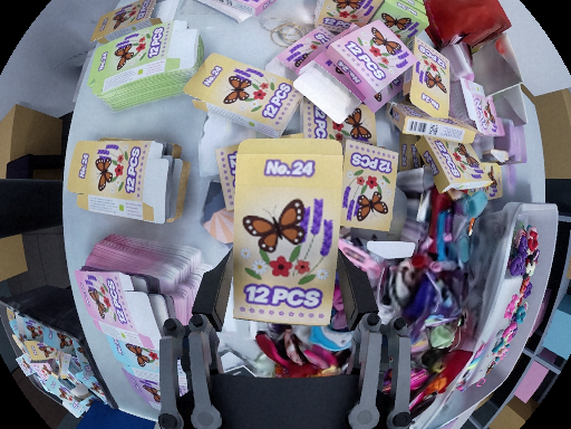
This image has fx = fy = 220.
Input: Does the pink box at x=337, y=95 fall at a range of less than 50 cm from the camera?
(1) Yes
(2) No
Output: 1
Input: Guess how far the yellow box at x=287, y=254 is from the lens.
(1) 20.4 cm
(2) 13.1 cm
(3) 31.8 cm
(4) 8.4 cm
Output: 2
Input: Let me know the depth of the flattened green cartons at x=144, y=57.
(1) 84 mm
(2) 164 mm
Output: 2
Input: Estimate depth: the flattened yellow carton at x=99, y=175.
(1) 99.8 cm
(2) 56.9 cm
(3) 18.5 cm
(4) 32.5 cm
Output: 3
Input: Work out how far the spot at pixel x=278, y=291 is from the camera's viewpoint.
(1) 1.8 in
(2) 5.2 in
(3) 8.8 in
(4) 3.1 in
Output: 2
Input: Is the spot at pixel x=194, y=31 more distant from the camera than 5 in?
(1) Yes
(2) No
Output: 1
